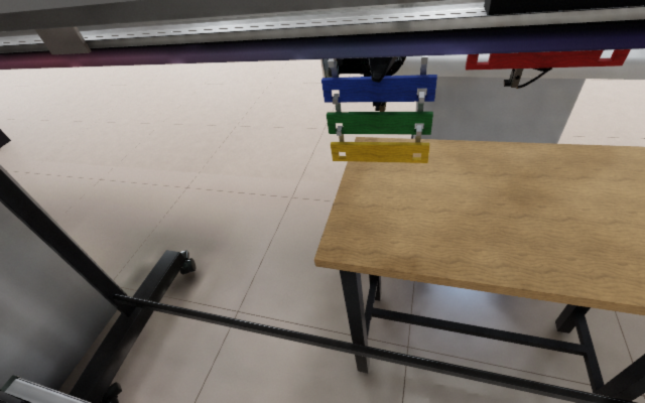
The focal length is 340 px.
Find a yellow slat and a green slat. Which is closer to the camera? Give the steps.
Yellow slat: at (374, 151), depth: about 55.7 cm
Green slat: at (407, 121), depth: about 50.5 cm
Compare the depths: 50.5 < 55.7
Closer to the camera: green slat
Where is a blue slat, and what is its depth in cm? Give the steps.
Pixel: (390, 90)
Edges: (321, 80), (437, 78)
Size in the image = sqrt((437 - 321)^2 + (80 - 78)^2) = 116 px
Real size: about 16.0 cm
Depth = focal length * real size / size in the image = 340 * 16.0 / 116 = 46.9 cm
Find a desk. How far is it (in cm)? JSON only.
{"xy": [563, 234], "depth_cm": 52.7}
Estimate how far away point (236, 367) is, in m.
1.078
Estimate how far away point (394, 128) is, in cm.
51.9
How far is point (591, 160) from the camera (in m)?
0.634
